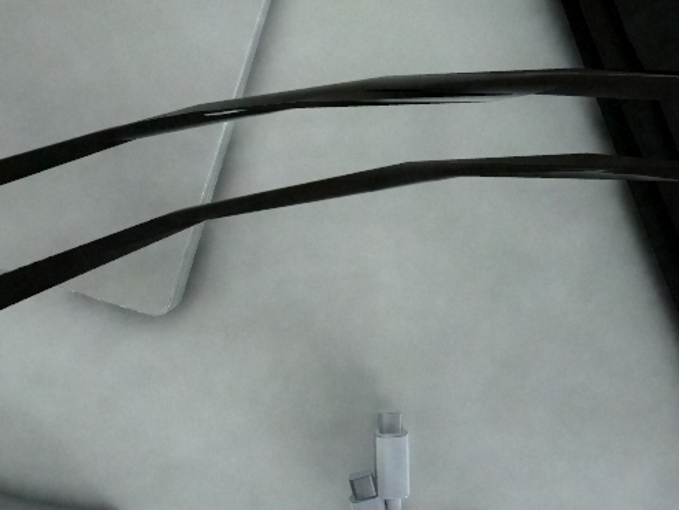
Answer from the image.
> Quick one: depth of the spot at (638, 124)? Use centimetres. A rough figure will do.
14cm or so.
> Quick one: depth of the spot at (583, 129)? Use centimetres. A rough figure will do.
16cm or so.
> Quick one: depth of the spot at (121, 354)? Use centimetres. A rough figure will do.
18cm or so.
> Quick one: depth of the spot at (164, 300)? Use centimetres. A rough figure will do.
16cm or so.
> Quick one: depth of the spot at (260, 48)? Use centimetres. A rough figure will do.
16cm or so.
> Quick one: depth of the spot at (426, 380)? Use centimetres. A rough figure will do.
17cm or so.
